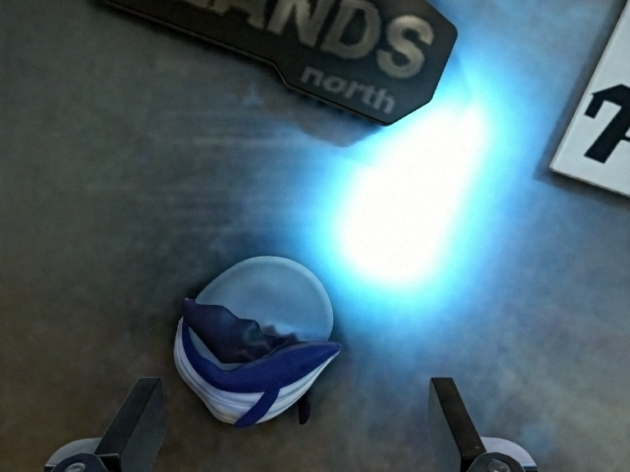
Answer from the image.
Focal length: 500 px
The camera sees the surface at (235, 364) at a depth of 0.205 m.
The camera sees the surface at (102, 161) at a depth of 0.203 m.
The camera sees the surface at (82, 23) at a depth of 0.197 m.
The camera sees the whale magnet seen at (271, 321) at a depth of 0.203 m.
